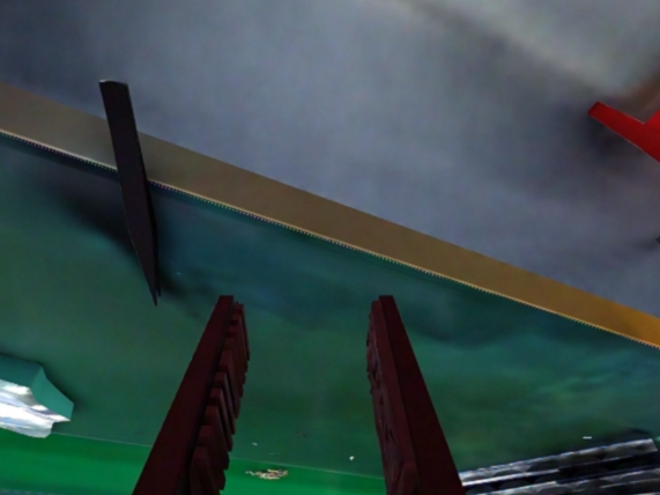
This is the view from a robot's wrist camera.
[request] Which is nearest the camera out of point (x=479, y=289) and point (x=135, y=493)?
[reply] Of point (x=479, y=289) and point (x=135, y=493), the shallower in depth is point (x=135, y=493).
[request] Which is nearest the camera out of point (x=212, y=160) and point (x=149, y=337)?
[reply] Of point (x=212, y=160) and point (x=149, y=337), the shallower in depth is point (x=212, y=160).
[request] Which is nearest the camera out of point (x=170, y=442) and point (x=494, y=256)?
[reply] Of point (x=170, y=442) and point (x=494, y=256), the shallower in depth is point (x=170, y=442).
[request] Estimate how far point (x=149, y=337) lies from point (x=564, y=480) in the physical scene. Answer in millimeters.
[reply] Straight-line distance, point (x=564, y=480) to point (x=149, y=337): 436 mm.
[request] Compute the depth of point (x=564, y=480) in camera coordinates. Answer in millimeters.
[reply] The camera sees point (x=564, y=480) at a depth of 395 mm.
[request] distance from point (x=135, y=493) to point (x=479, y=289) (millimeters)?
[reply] The vector from point (x=135, y=493) to point (x=479, y=289) has a length of 192 mm.
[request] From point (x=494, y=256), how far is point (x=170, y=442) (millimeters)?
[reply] From point (x=494, y=256) to point (x=170, y=442) it is 1396 mm.
